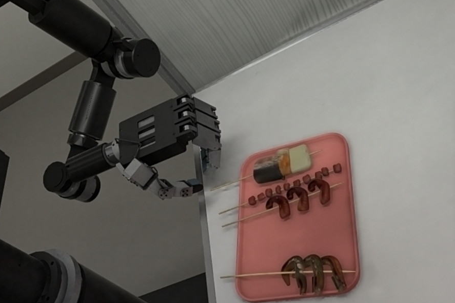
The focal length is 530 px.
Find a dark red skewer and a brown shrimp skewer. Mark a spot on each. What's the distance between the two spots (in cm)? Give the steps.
Dark red skewer: at (324, 199), depth: about 89.5 cm
Brown shrimp skewer: at (307, 262), depth: about 86.0 cm
Difference across the image: about 10.8 cm
Depth difference = 89.5 - 86.0 = 3.5 cm
Distance = sqrt(difference across the image^2 + depth difference^2) = sqrt(10.8^2 + 3.5^2) = 11.4 cm
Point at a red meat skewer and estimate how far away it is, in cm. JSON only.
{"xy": [262, 196], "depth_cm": 97.4}
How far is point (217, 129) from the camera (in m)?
0.951
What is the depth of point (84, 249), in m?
2.347
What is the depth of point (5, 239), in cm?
271.9
